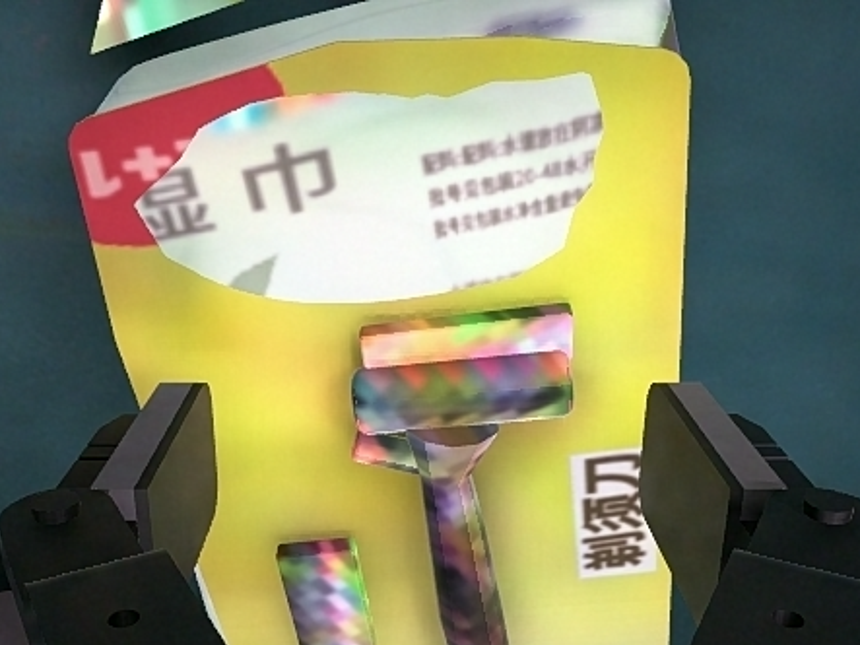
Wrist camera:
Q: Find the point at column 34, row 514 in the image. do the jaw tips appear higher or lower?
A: Higher
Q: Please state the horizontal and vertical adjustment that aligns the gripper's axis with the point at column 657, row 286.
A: 3.8 centimeters right, 2.0 centimeters up
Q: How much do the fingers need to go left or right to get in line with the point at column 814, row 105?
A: 7.5 centimeters right
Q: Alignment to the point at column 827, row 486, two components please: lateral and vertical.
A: 9.9 centimeters right, 4.7 centimeters down
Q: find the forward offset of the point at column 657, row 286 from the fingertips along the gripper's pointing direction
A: 1.8 centimeters
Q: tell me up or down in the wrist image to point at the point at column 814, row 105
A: Up
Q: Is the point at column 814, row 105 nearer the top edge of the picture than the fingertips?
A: Yes
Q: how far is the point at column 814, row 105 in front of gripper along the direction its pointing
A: 5.6 centimeters
